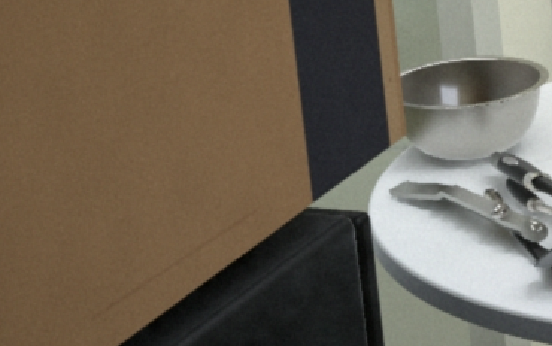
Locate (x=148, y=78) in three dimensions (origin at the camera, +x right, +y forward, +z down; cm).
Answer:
(-9.8, 223.5, -7.3)

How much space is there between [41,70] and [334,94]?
450mm

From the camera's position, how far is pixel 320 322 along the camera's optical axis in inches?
97.88

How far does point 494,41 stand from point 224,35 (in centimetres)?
146.1

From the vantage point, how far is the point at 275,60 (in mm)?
2405

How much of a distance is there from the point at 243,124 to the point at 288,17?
112 mm

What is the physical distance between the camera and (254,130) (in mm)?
2382

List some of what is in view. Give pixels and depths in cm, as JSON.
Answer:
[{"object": "kitchen utensil", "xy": [548, 257], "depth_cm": 275.6}, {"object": "steel bowl", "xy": [466, 90], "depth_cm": 327.1}]

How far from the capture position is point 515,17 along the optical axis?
12.543ft

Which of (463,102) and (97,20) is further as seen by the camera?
(463,102)

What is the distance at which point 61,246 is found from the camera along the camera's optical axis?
7.033 feet

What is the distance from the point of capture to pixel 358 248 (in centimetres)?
254.4

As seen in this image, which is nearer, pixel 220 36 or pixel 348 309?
pixel 220 36

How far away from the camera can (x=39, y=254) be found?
2118mm

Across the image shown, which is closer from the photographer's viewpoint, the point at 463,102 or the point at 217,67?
the point at 217,67

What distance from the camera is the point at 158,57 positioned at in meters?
2.25

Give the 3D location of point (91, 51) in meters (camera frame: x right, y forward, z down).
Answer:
(-0.137, 2.163, -0.090)

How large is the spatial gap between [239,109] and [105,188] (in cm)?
20.5
